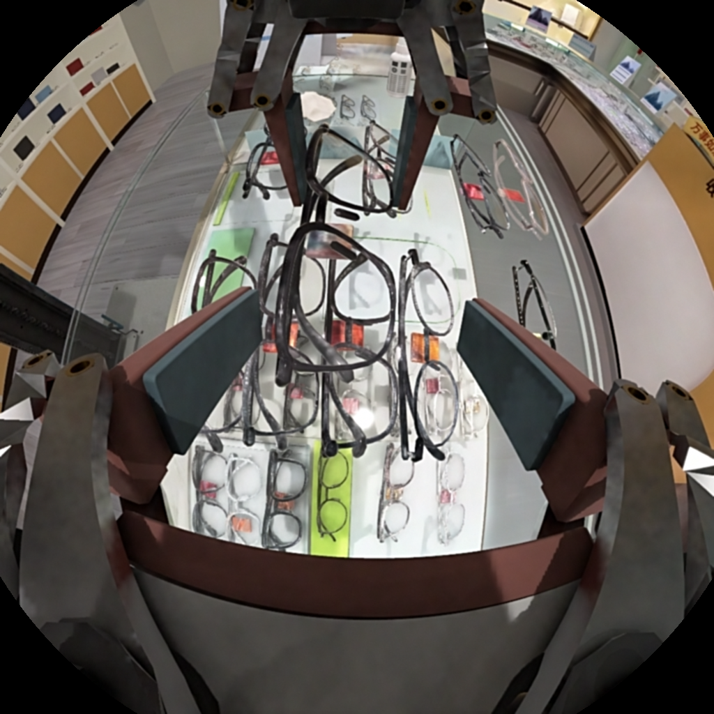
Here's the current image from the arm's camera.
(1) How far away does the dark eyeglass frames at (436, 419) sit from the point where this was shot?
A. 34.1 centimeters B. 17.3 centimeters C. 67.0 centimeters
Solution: B. 17.3 centimeters
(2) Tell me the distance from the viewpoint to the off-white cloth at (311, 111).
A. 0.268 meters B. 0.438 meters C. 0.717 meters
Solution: A. 0.268 meters
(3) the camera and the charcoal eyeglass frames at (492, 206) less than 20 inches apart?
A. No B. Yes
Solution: B. Yes
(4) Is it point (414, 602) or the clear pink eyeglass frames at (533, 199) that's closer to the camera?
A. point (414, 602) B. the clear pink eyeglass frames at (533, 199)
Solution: A. point (414, 602)
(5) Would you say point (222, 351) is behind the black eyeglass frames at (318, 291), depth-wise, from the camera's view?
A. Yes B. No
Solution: B. No
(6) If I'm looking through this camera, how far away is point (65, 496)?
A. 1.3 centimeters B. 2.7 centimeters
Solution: A. 1.3 centimeters
